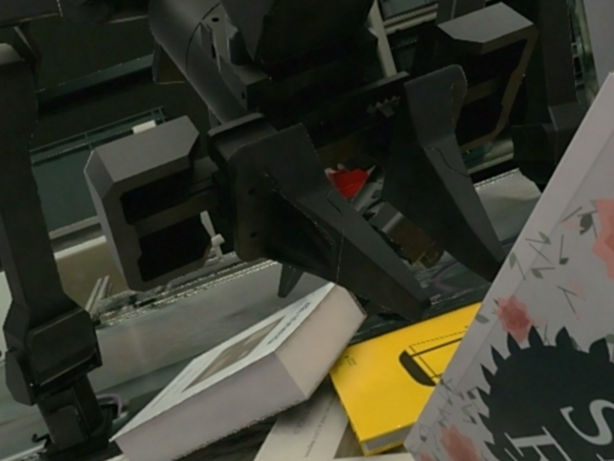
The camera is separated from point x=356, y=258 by 211 mm.
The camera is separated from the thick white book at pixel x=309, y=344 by 495 mm.
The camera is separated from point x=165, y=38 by 293 mm.
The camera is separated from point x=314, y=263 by 233 mm.
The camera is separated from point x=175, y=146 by 205 mm.
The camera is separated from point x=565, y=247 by 150 mm.
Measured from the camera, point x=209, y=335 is 879 mm away.
